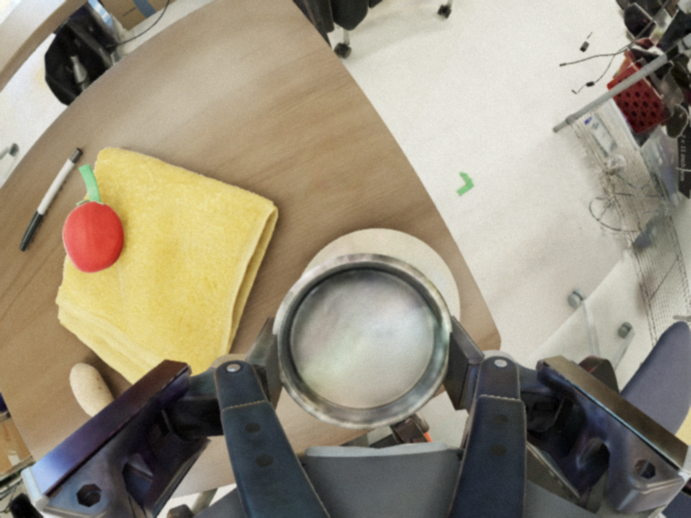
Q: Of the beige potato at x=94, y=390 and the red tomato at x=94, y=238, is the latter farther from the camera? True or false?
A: False
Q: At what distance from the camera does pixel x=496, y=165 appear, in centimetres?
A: 95.2 cm
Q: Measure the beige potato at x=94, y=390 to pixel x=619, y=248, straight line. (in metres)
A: 1.614 m
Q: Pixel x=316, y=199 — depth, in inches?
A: 8.8 in
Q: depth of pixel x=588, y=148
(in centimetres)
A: 96.6 cm
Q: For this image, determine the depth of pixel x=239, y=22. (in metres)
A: 0.227 m
